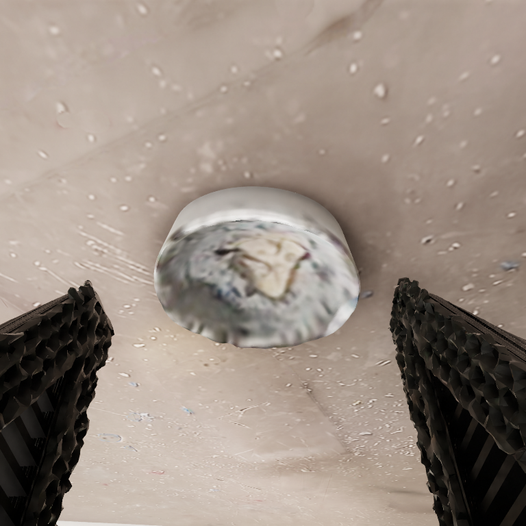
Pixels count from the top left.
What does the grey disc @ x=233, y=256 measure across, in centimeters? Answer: Close to 4.7 cm.
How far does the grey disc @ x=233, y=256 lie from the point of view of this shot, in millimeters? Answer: The camera is 112 mm from the grey disc @ x=233, y=256.
